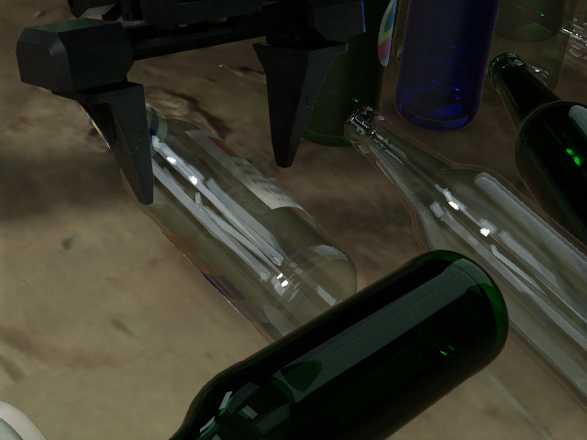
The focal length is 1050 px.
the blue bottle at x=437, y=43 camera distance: 71.1 cm
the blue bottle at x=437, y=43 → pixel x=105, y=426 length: 35.9 cm
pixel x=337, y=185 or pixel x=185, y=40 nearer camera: Pixel x=185, y=40
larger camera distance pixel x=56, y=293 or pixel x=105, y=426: Pixel x=56, y=293
